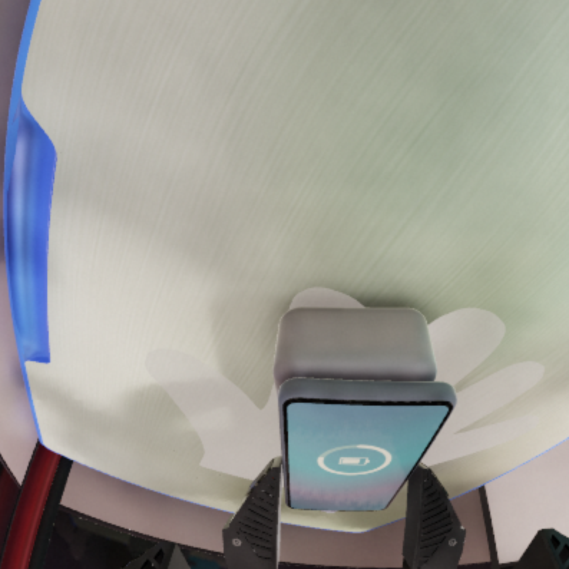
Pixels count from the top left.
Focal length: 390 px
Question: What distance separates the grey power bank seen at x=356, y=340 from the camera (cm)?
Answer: 16 centimeters

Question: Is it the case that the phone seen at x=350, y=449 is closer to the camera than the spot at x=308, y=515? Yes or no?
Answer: yes

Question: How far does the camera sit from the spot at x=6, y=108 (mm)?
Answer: 128 millimeters

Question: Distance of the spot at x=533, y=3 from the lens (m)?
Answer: 0.08 meters

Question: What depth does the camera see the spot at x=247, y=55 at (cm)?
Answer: 11 centimeters

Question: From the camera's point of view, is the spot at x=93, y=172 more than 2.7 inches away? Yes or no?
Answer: yes

